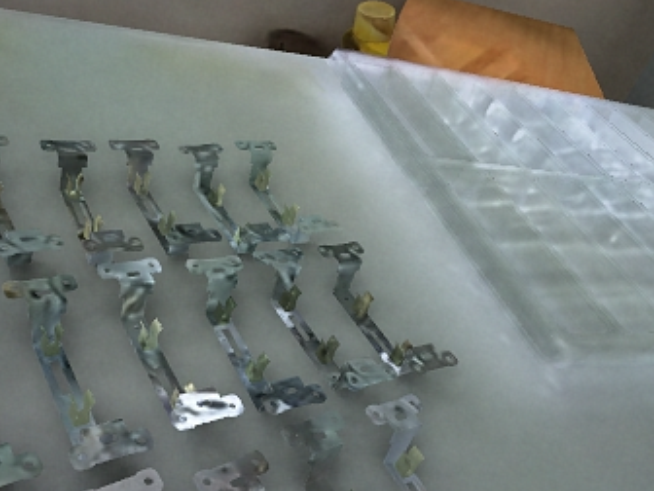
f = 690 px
Query: Work out how far the surface at [63, 90] is from the surface at [384, 221].
Result: 24.8 centimeters
Query: Work out how far the surface at [275, 468] is from the surface at [250, 279].
Result: 12.7 centimeters
Query: Work out how far the surface at [104, 449] is from the surface at [413, 322].
Result: 21.1 centimeters
Query: As seen in the photo, which lies farther from the camera: the surface at [384, 221] or the surface at [275, 468]?
Result: The surface at [384, 221].
